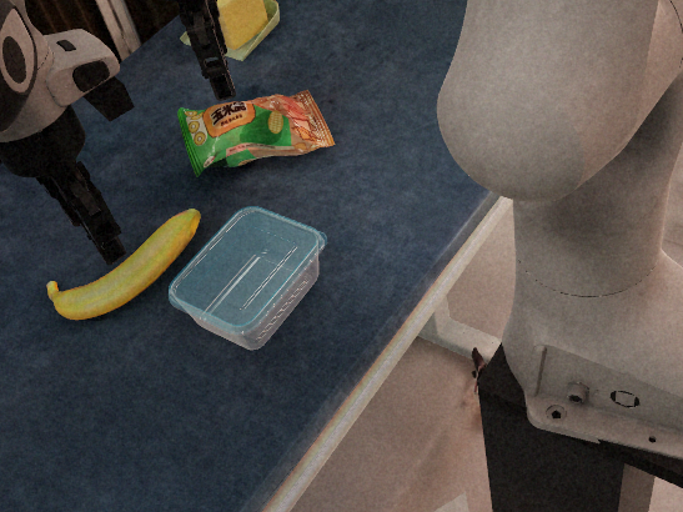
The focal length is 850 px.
In this photo, of the clear plastic container at column 305, row 281 and the spot at column 290, row 90, the one closer to the camera is the clear plastic container at column 305, row 281.
The depth at the yellow banana at column 180, row 232 is 93.0 cm.
From where the picture was taken, the spot at column 225, row 180 is about 101.8 cm away.
Judging by eye, the spot at column 317, row 89 is 110.3 cm from the camera.
As for the spot at column 171, row 212 and the spot at column 536, row 294, the farther away is the spot at column 171, row 212.
The spot at column 606, row 433 has a depth from the camera of 69.4 cm.
The distance between the camera and the spot at column 206, row 75 comes out to 86.2 cm.
